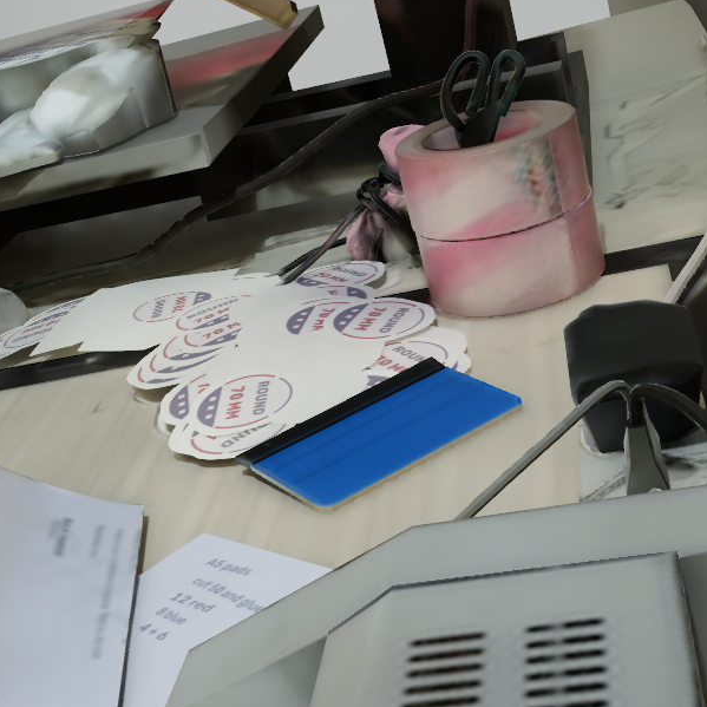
What's the camera depth reading for the blue squeegee near column 406, row 412? 74 cm.
What is the distance between the camera and pixel column 332, row 616? 41 cm.
Camera-to-pink tape roll near column 442, row 192 range? 83 cm.
